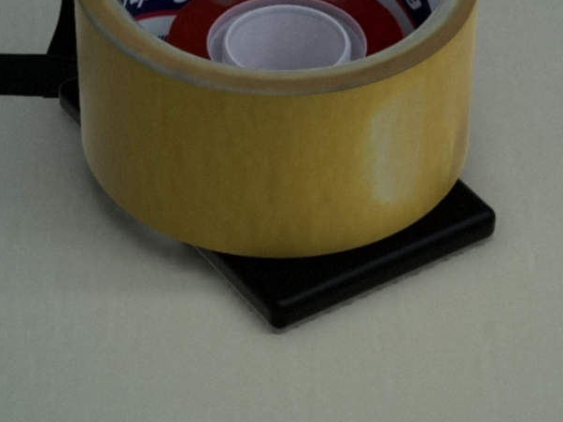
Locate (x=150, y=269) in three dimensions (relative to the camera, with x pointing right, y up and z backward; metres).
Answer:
(-0.030, -0.013, -0.650)

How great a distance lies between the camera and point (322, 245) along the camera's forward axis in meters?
0.64

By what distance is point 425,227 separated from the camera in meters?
0.65

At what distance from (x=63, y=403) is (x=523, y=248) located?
11.5cm

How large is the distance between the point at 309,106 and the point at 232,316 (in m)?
0.06

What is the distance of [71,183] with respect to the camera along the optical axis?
0.67 m

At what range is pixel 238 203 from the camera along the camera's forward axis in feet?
2.07

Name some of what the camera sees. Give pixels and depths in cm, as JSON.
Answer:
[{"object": "flat black slab", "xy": [281, 286], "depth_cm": 63.4}]

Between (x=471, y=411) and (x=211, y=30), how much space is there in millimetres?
110

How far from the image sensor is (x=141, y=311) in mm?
640

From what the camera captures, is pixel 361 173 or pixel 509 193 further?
pixel 509 193

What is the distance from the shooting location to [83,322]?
637 millimetres

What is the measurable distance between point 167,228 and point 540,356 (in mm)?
88

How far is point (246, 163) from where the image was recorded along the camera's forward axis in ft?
2.04

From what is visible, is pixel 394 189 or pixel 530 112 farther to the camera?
pixel 530 112

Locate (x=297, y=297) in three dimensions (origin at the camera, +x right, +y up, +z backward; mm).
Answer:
(3, -19, -632)

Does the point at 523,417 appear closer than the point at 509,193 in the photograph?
Yes

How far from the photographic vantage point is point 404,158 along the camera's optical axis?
63.4 cm
